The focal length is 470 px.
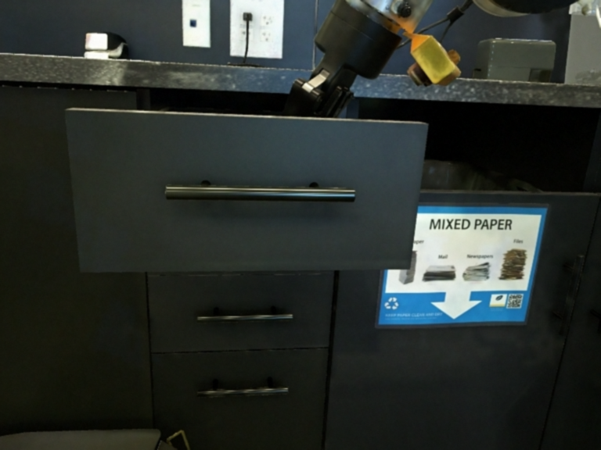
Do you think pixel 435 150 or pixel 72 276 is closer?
pixel 72 276

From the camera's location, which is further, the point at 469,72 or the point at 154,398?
the point at 469,72

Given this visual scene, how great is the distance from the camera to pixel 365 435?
0.901 m

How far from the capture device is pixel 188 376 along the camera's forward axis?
31.97 inches

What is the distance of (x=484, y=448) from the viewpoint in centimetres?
95.4

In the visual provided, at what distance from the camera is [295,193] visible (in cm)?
38.2

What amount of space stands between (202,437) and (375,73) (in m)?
0.711

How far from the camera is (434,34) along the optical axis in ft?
4.249

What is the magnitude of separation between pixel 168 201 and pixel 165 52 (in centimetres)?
94.2

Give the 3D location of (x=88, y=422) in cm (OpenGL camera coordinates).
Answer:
(-36.6, -34.0, -80.9)

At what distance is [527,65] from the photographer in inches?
42.67

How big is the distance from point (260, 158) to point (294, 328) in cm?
47.1

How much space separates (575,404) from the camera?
951 millimetres

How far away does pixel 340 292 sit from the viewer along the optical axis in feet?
2.626

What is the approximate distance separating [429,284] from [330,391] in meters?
0.266

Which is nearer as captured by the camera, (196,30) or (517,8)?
(517,8)

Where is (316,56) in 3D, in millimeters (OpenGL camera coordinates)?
(43, 456, -1269)
